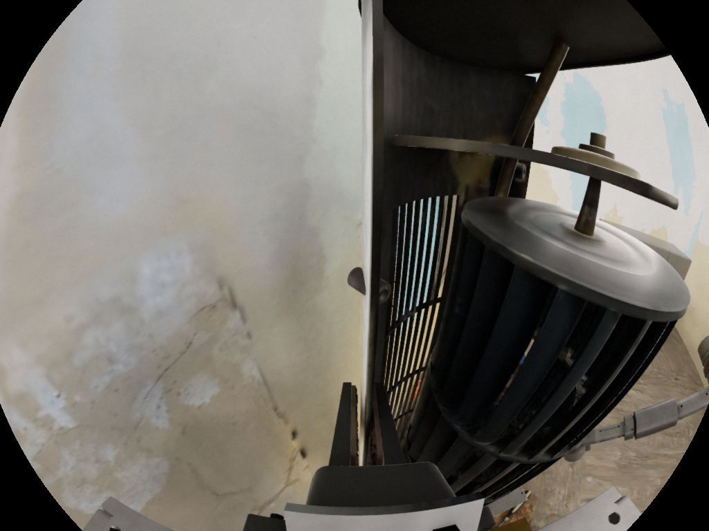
So is the surface at column 282, row 175 further from the camera than 200 mm, would you say?
A: No
B: Yes
A
So is the surface at column 531, row 227 further from the camera than 50 mm, would you say?
A: Yes
B: No
A
So is the surface at column 215, row 193 further from the camera than 60 mm, would you say?
A: Yes
B: No
A
So is the surface at column 551, row 384 further from the camera than 300 mm, would you say?
A: Yes
B: No
B
So is the surface at column 544, row 243 further from the camera than 40 mm, would you say?
A: No
B: Yes
B
So is the surface at column 449, row 403 further from the camera than 180 mm, would you say?
A: Yes
B: No
B
Give me the range from the camera to the surface at column 482, row 245.
A: 31 mm
B: 315 mm
C: 67 mm
D: 146 mm
C
